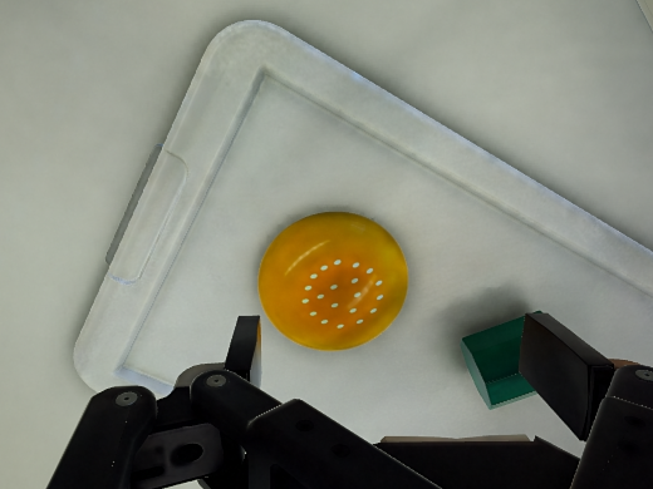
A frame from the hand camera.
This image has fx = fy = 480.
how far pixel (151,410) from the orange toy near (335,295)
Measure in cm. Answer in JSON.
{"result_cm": 12.3}

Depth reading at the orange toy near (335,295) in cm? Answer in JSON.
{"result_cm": 21.4}

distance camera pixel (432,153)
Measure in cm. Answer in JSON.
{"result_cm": 21.0}

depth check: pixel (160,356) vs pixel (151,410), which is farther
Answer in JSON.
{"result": "pixel (160,356)"}

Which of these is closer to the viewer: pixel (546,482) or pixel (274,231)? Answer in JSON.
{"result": "pixel (546,482)"}

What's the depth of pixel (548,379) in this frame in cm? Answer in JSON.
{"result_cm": 14.3}

